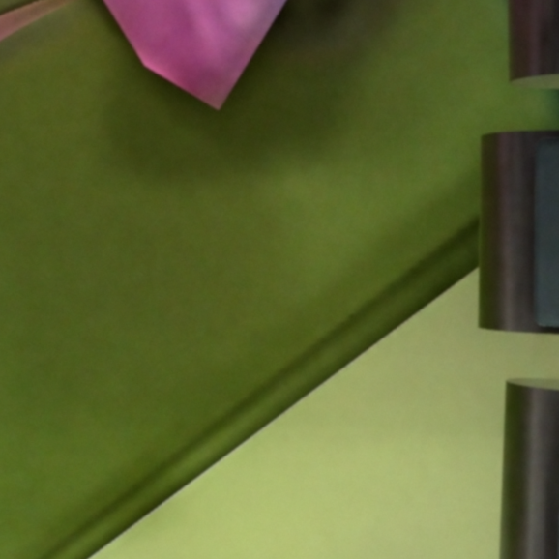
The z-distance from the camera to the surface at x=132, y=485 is 21.3 cm.
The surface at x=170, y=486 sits 21.5 cm from the camera.
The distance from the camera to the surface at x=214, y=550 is 21.5 cm.
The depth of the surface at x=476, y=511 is 22.2 cm.
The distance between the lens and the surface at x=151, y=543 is 21.2 cm.
